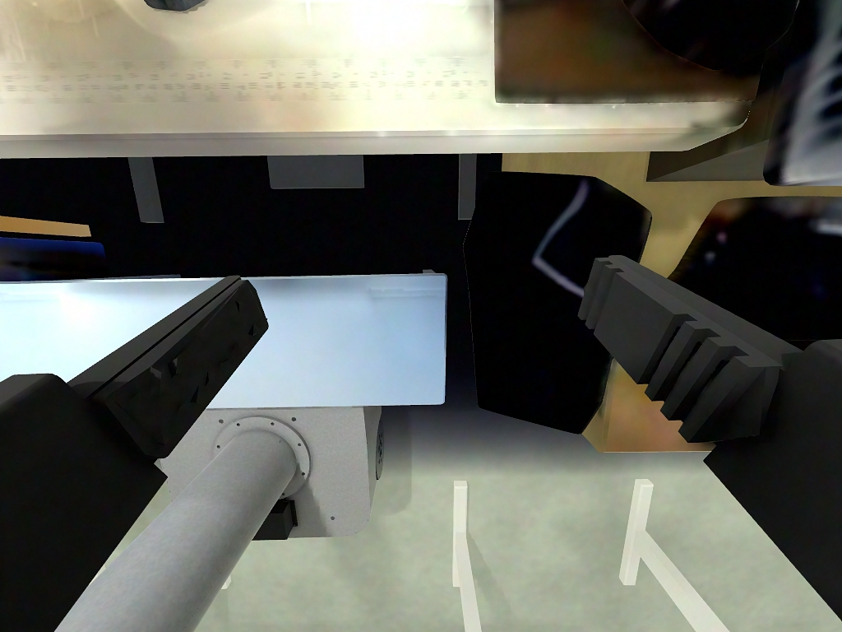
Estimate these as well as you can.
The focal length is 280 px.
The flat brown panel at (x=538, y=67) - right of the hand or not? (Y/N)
Y
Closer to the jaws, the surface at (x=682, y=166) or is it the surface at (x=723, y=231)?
The surface at (x=682, y=166)
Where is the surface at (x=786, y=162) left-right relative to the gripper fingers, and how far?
25.8 cm to the right
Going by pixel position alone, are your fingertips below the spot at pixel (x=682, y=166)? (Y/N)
Y
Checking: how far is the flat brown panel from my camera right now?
18.9 cm
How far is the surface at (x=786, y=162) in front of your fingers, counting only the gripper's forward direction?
16.1 cm
